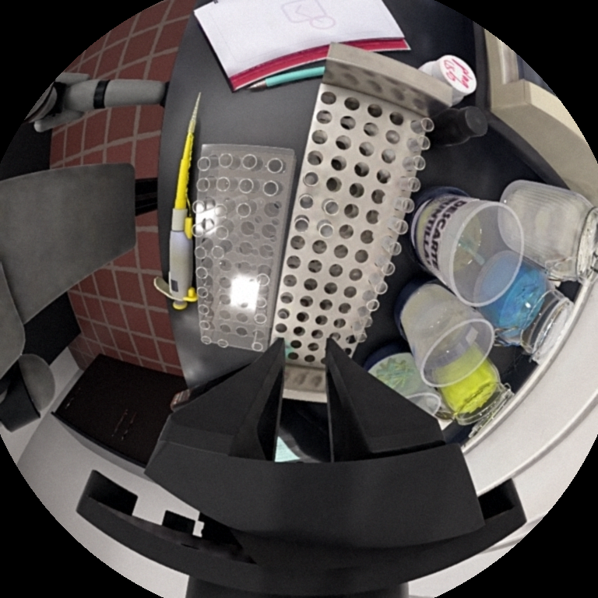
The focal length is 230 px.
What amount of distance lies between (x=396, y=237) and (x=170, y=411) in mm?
1880

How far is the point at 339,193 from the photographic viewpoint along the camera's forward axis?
0.168 m

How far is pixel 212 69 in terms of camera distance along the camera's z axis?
0.146 metres

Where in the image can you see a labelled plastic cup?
[484,258]

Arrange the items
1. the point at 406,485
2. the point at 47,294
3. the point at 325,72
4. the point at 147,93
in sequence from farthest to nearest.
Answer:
the point at 147,93 → the point at 47,294 → the point at 325,72 → the point at 406,485

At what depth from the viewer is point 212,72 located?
0.486 feet

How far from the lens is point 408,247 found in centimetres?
22.9

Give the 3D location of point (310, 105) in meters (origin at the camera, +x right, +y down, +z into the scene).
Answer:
(0.012, -0.201, 0.175)

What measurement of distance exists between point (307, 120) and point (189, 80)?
0.154m

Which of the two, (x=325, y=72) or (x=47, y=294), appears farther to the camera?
(x=47, y=294)

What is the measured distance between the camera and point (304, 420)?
0.371 metres

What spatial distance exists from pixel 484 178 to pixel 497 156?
0.149ft

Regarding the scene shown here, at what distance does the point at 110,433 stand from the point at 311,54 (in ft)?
7.020

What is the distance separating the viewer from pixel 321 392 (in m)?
0.234

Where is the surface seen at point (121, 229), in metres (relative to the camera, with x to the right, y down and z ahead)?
(-0.301, -0.118, 0.287)

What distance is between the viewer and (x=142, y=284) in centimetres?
130.5

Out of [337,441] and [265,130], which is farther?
[265,130]

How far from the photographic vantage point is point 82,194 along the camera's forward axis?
181 mm
